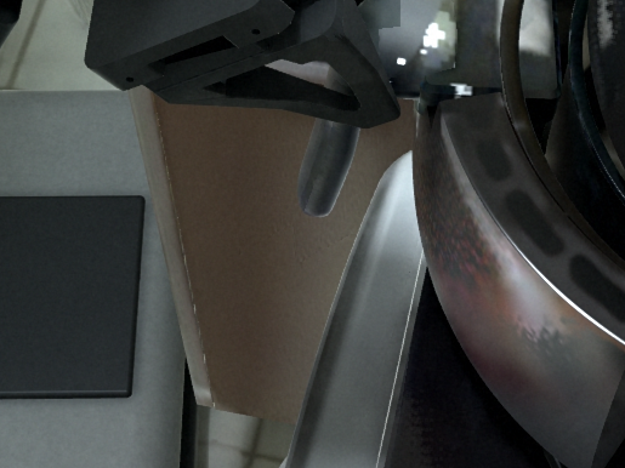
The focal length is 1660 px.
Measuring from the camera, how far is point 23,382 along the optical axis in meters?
1.444

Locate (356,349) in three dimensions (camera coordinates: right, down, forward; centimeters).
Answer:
(1.9, 5.0, 71.8)

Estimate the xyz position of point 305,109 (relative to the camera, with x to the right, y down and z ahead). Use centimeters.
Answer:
(-0.2, -3.9, 52.3)

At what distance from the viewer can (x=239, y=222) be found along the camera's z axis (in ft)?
3.589

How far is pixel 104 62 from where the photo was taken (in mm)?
466

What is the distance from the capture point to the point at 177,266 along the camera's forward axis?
1173 millimetres

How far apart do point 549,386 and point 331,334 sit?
22.0cm

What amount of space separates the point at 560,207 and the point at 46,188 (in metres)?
1.106

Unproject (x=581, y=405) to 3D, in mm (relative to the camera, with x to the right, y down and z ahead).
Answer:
(82, 52, 504)

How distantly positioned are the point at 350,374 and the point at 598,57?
257mm

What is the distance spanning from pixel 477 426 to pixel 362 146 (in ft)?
1.328

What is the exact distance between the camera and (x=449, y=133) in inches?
19.72

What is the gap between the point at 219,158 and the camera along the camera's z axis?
1.027 m

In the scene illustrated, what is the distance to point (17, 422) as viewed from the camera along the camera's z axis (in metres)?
1.434

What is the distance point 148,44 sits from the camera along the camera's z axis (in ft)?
1.500

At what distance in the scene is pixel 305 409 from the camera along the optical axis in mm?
706
